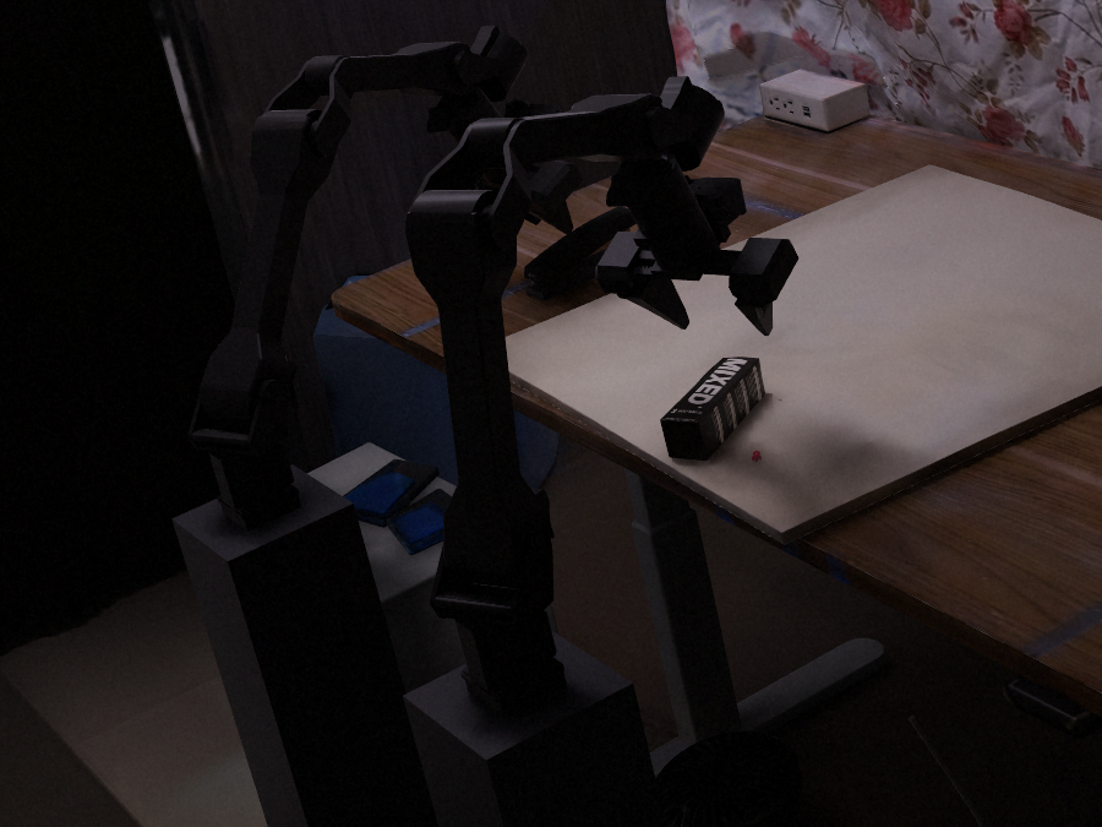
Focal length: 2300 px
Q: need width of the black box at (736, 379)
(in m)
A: My estimate is 0.06 metres.
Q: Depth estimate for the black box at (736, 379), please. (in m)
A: Approximately 2.19 metres.
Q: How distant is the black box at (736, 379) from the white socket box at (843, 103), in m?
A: Roughly 0.85 metres in a straight line.
